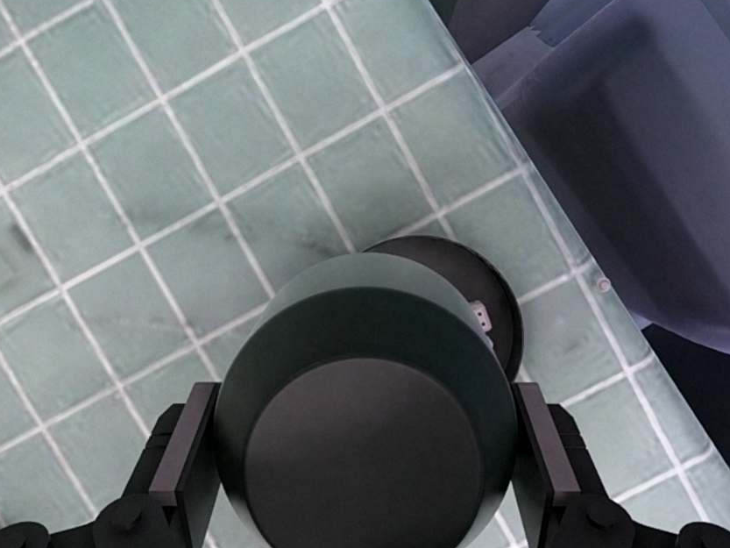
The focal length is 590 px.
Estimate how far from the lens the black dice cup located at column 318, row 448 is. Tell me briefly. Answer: Depth: 12.0 centimeters.
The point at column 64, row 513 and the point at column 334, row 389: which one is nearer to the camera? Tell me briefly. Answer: The point at column 334, row 389 is nearer.
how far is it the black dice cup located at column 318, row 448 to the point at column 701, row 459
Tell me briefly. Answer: 20.7 centimeters or so.
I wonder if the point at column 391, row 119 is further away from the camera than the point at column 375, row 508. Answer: yep
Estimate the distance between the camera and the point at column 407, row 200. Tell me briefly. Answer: That's 24.4 centimeters.
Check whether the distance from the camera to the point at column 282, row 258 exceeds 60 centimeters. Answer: nope
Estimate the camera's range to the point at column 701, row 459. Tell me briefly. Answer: Depth: 25.3 centimeters.
